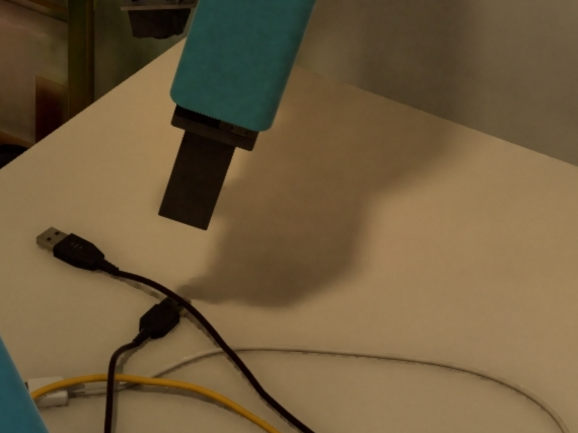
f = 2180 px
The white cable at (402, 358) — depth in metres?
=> 1.04
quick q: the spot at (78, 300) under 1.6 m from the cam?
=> Yes
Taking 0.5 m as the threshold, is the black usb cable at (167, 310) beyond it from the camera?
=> Yes
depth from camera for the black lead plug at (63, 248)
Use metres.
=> 1.09
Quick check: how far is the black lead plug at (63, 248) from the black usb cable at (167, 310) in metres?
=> 0.07
